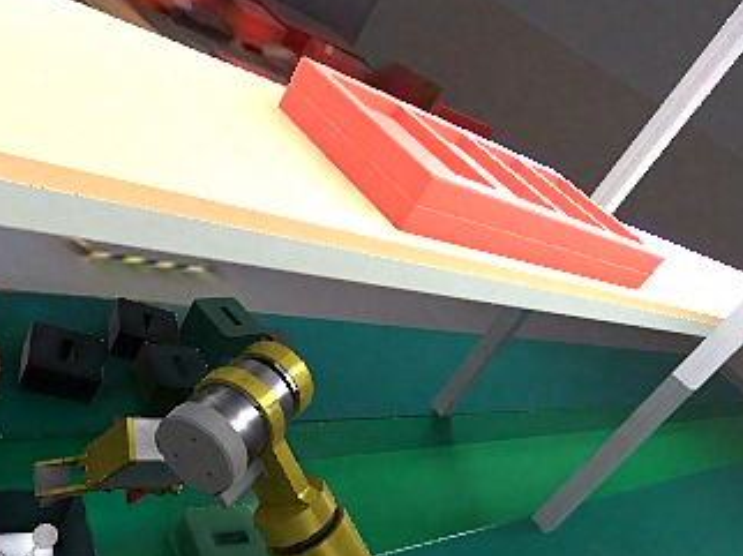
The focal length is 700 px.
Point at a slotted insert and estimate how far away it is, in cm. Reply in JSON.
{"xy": [148, 326], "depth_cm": 121.5}
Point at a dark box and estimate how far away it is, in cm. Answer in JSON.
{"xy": [72, 522], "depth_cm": 80.9}
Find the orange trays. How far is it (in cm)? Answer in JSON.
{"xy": [351, 125], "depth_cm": 62.3}
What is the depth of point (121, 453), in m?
0.595
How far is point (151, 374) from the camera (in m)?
1.090
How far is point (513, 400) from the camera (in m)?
1.862
